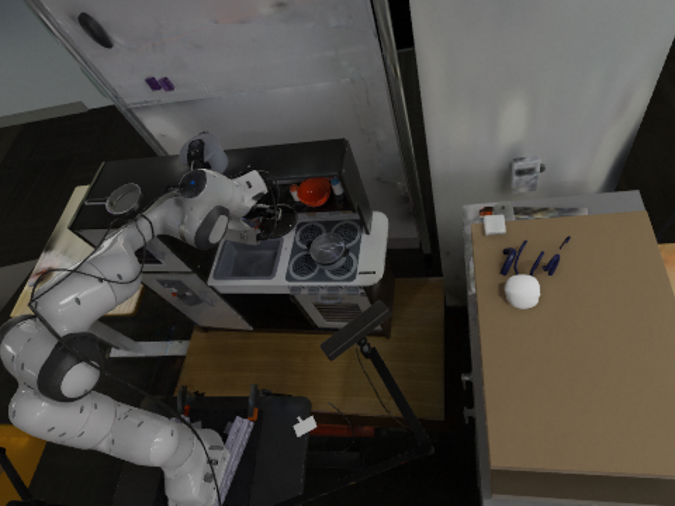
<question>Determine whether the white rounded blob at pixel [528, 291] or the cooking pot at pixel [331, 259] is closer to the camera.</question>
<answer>the white rounded blob</answer>
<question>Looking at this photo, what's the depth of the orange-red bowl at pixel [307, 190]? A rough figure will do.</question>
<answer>1.5m</answer>
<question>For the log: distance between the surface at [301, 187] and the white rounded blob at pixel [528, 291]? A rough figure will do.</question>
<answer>0.8m</answer>
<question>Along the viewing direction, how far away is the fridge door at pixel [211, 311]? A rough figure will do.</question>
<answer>1.9m</answer>
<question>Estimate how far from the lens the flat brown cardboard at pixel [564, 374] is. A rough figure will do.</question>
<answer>0.8m</answer>
